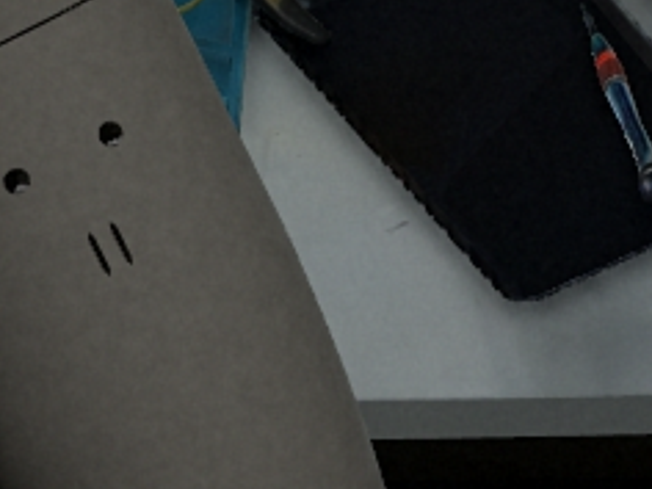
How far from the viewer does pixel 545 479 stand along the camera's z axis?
11.618 ft

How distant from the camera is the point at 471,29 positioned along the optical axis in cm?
276.5

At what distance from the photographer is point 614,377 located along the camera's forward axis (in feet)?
8.576

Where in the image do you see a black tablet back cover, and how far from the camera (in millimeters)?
[482,4], 2775 millimeters

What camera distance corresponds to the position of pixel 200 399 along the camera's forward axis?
2020 millimetres

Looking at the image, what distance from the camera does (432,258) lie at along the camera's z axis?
2.676 meters

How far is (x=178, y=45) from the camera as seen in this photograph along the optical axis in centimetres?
204.4

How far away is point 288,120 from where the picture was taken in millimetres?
2746

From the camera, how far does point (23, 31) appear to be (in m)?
2.028

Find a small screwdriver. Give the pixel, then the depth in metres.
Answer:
[611, 81], 2.717 metres

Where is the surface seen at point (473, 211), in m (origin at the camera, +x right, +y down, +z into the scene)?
(0.056, -0.013, 2.688)
